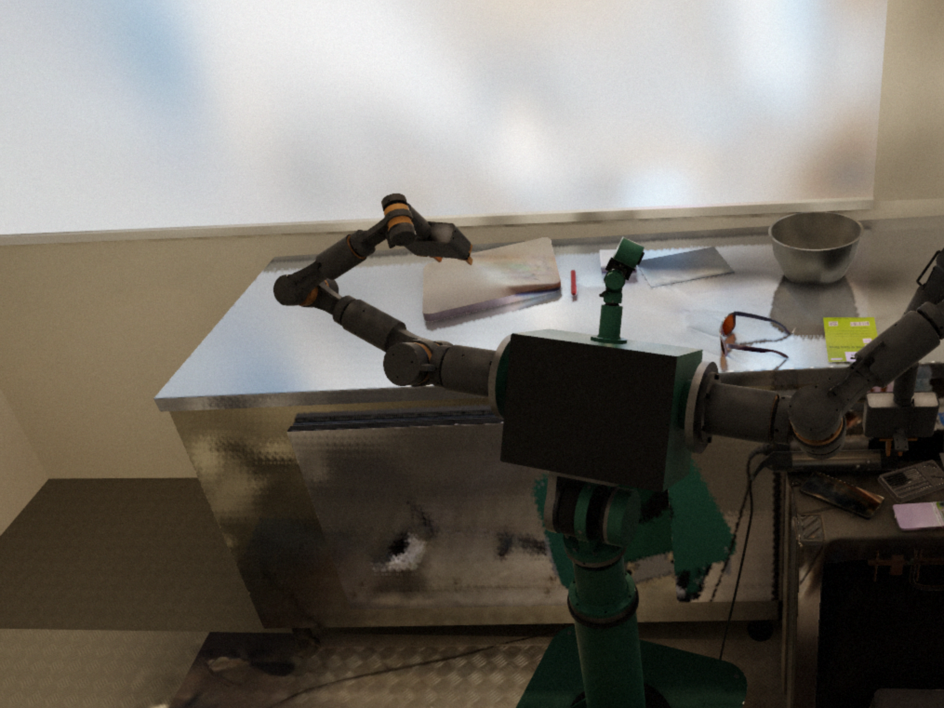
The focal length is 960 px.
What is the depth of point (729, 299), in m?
2.349
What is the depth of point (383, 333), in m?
2.000
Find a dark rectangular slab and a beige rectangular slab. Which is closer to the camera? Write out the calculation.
Dark rectangular slab: at (857, 497), depth ≈ 204.7 cm
Beige rectangular slab: at (535, 271), depth ≈ 252.9 cm
Compare the depths: 204.7 < 252.9
Closer: dark rectangular slab
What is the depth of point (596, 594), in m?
1.879
